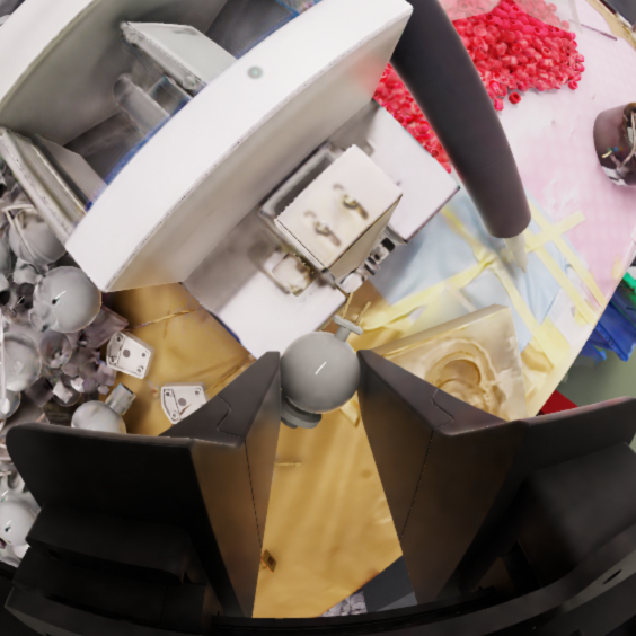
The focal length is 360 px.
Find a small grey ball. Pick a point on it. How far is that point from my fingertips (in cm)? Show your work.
Where the fingertips would meet: at (312, 366), depth ≈ 11.0 cm
Small grey ball: at (303, 365), depth ≈ 9.4 cm
Ahead = object depth − fingertip depth = 9.4 − 11.0 = -1.6 cm
Right of the fingertips ≈ -0.2 cm
Down from the fingertips ≈ -0.3 cm
Straight-line distance = √(ahead² + right² + down²) = √((-1.6)² + (-0.2)² + (-0.3)²) = 1.6 cm
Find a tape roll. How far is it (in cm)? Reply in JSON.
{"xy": [610, 124], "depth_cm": 19.7}
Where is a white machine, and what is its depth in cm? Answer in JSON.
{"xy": [205, 116], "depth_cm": 7.9}
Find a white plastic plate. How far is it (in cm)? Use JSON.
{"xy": [131, 349], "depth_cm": 22.0}
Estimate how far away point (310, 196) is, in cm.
12.4
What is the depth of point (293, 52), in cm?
7.7
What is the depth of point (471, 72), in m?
0.11
